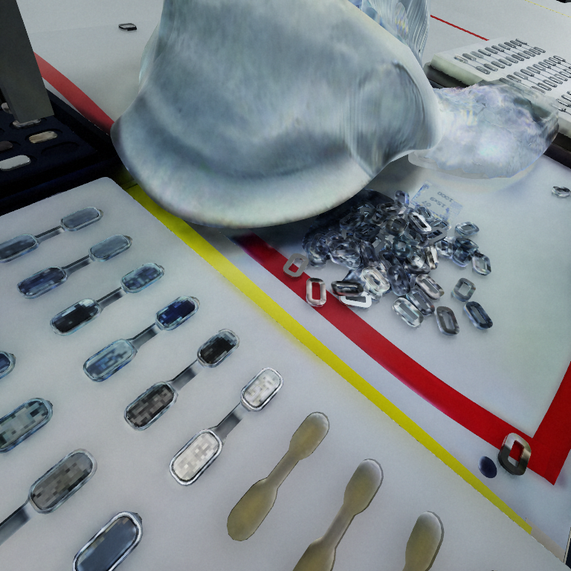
### Are the camera and the spot at (521, 73) less than 6.6 inches apart? Write 1 for yes and 0 for no.
0

### Depth of the spot at (96, 213) from the viewer?
5.5 inches.

### Camera-to-crumpled plastic bag at (479, 132) range?
9.0 inches.

### At what distance from the camera does the spot at (392, 462) appear?
4.1 inches.

### How far does the spot at (519, 24) lie from the point of view of this shot?
25.2 inches.

